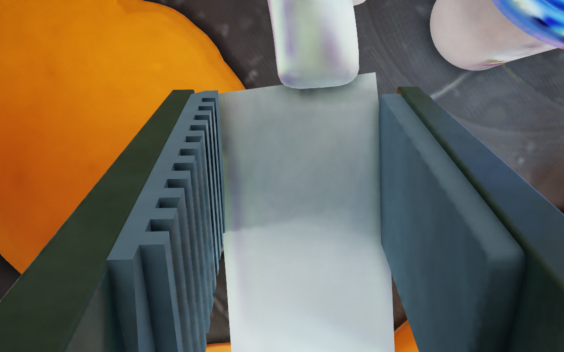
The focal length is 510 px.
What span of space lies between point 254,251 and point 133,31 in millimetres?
196

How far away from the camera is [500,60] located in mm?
225

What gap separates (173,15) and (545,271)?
24.1cm

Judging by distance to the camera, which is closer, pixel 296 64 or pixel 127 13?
pixel 296 64

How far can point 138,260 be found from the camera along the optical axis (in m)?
0.041

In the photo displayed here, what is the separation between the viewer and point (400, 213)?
0.069 meters

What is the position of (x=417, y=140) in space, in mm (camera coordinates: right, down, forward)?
(17, -4, 62)

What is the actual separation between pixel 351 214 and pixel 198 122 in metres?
0.031

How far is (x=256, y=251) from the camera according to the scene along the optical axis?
0.285 feet

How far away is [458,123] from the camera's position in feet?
0.215

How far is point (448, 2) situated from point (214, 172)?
18.7 cm

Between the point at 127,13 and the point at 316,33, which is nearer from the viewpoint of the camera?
the point at 316,33

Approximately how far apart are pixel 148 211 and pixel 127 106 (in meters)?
0.217

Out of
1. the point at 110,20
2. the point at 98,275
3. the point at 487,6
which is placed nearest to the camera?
the point at 98,275

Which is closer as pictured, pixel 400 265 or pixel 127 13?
pixel 400 265

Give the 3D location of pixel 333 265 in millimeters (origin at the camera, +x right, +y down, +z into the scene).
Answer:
(8, 15, 84)

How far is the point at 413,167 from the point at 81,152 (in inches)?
8.64

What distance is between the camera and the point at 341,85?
84 mm

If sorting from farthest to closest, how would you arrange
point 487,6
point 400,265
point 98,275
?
point 487,6 > point 400,265 > point 98,275

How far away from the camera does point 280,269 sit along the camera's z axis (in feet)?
0.282

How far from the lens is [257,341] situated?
86 millimetres

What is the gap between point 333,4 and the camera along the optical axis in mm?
78

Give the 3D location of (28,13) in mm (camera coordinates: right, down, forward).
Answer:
(-124, -79, 250)
